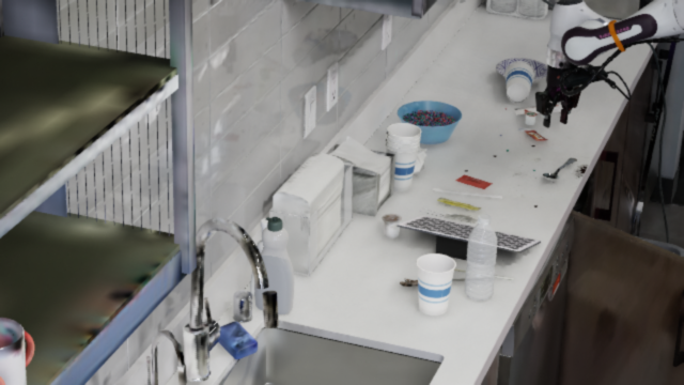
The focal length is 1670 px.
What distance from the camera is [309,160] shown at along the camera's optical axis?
3.928 m

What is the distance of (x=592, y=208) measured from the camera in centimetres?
474.8

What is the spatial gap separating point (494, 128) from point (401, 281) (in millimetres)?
922

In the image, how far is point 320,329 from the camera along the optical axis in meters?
3.618

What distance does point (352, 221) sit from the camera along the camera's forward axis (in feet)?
13.349

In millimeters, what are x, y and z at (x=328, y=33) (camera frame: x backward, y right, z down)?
(-4061, -33, -386)

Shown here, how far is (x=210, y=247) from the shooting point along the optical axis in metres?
3.553

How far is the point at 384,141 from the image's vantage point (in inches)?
176.84

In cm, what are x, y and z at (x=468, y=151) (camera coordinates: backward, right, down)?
(-445.2, 33.8, -11.0)

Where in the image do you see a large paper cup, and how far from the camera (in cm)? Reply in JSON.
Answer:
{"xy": [430, 285], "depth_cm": 363.8}

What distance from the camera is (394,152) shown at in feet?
13.678

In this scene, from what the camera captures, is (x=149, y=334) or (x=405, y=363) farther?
(x=405, y=363)

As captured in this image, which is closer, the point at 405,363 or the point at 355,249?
the point at 405,363

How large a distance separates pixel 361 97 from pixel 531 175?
1.627 feet

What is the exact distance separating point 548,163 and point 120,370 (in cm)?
159.0

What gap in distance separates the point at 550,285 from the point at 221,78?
108.3 cm

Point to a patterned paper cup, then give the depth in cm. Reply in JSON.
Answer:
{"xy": [515, 81], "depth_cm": 472.4}

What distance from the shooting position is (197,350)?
11.068ft

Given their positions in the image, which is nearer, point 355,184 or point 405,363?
point 405,363
